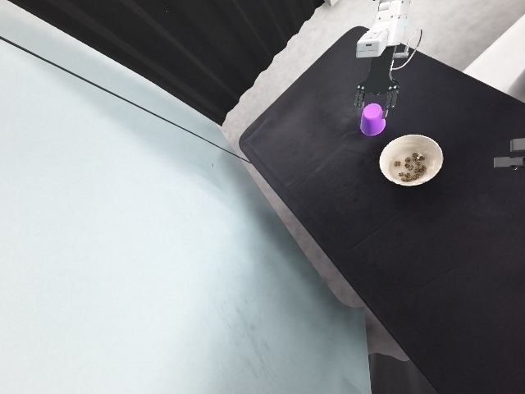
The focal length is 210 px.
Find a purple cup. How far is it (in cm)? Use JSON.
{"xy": [372, 124], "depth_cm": 55.2}
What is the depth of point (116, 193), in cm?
60.5
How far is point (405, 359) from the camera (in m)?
1.094
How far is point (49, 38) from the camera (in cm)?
87.8
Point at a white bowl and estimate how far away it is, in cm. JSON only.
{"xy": [432, 165], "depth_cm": 53.8}
